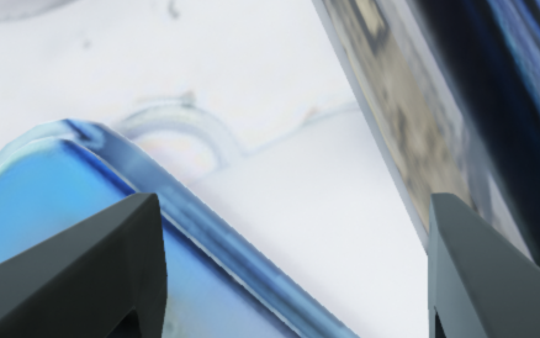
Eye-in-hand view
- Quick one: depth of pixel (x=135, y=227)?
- Its depth is about 11.6 centimeters.
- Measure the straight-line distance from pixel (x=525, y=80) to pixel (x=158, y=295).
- roughly 11.3 centimeters
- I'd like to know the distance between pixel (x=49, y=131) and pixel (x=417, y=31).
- That's roughly 16.9 centimeters.
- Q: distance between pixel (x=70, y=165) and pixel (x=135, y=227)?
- I'd say 24.3 centimeters.
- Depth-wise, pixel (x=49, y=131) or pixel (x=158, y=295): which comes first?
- It looks like pixel (x=158, y=295) is nearer.
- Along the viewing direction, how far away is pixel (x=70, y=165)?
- Close to 35.4 centimeters.
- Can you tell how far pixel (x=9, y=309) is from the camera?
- That's 8.4 centimeters.
